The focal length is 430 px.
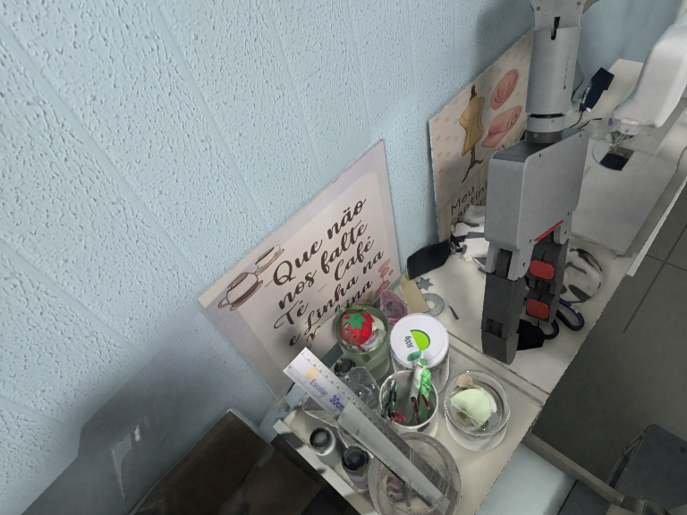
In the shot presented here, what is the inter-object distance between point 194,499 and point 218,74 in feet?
1.76

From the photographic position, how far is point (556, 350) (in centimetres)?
67.7

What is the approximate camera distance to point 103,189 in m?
0.33

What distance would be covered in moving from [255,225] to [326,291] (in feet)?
0.63

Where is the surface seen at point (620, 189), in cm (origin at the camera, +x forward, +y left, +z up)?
(77.6, -49.8, 12.3)

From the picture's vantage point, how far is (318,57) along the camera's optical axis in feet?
1.40

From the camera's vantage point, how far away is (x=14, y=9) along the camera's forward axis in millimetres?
250

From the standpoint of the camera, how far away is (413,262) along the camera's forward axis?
799 mm

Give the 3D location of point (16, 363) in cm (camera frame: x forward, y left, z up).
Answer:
(34.6, 26.3, -8.5)

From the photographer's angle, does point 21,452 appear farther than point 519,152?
No

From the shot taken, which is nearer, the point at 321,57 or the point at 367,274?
the point at 321,57

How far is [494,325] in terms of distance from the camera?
59.3 centimetres

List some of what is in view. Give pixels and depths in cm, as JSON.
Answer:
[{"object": "clear jar", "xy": [469, 437], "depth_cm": 56.1}, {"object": "text sign", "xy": [276, 313], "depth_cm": 56.4}, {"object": "white jar lid", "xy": [432, 341], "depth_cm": 60.6}, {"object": "white ruler", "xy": [302, 366], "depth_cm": 46.7}]

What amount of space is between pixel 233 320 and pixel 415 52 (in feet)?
1.29

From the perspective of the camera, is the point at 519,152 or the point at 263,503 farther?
the point at 263,503

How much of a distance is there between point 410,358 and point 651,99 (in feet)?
1.93

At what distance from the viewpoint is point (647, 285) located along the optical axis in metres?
1.50

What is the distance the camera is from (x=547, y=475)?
710 mm
